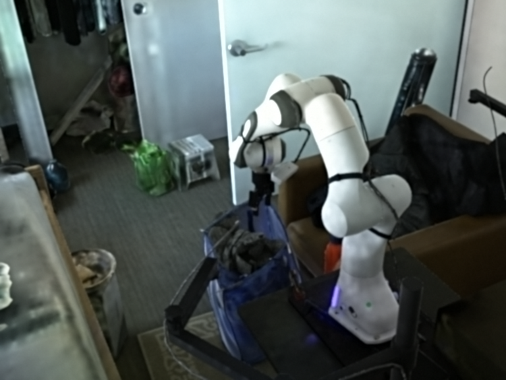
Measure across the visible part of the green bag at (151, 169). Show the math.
Actual span ≈ 35.3 cm
Opposite edges: (142, 140), (159, 194)
Apparent span = √((159 − 142)² + (194 − 140)²) = 57 px
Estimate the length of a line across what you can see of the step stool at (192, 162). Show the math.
Actual span ≈ 26.3 cm
Opposite edges: (185, 138), (197, 179)
Apparent span = √((197 − 185)² + (179 − 138)²) = 43 px
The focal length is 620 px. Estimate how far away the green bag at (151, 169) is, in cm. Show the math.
Depth = focal length × actual span ÷ apparent span = 620 × 35.3 ÷ 57 = 384.0 cm
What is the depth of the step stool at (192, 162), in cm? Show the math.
Depth = focal length × actual span ÷ apparent span = 620 × 26.3 ÷ 43 = 379.2 cm
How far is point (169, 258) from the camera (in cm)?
316.3
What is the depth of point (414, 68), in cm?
280.5
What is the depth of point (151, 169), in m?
3.56
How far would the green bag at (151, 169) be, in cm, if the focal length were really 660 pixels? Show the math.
Depth = focal length × actual span ÷ apparent span = 660 × 35.3 ÷ 57 = 408.7 cm
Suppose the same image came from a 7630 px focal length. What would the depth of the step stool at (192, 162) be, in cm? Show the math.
Depth = focal length × actual span ÷ apparent span = 7630 × 26.3 ÷ 43 = 4666.7 cm
